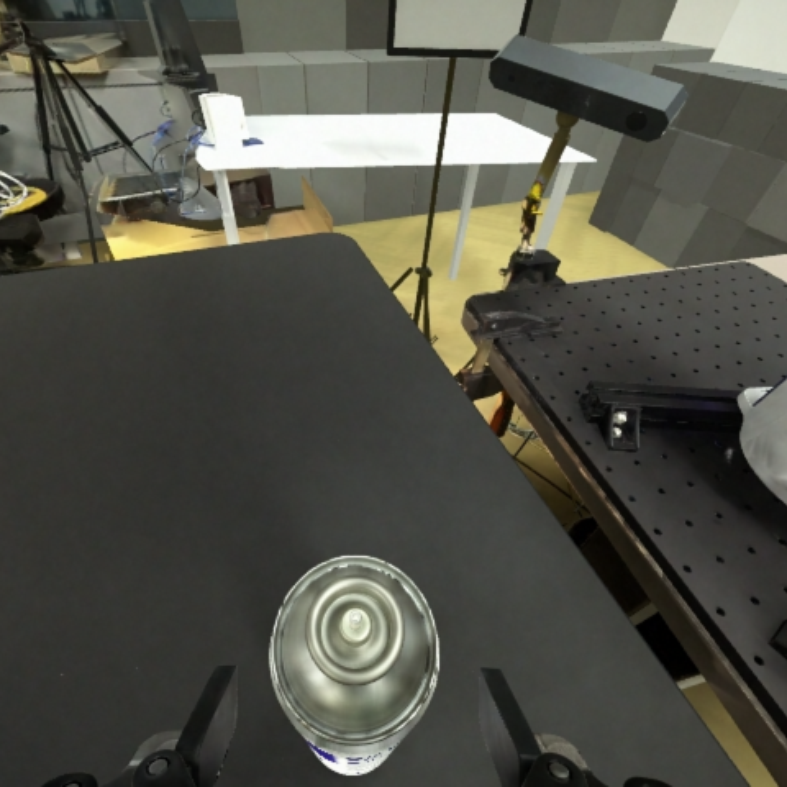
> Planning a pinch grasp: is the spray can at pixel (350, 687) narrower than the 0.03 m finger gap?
no
